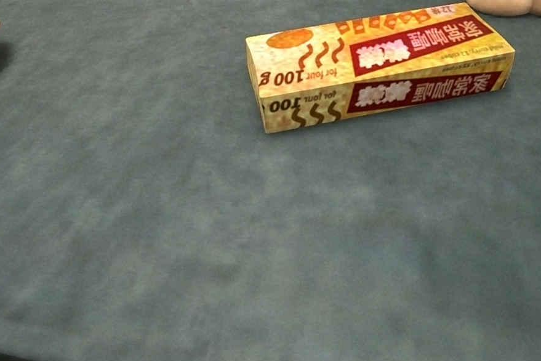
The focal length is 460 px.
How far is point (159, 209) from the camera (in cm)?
23.4
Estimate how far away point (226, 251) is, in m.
0.213
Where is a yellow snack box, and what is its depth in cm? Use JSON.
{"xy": [320, 71], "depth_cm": 26.5}
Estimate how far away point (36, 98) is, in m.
0.315
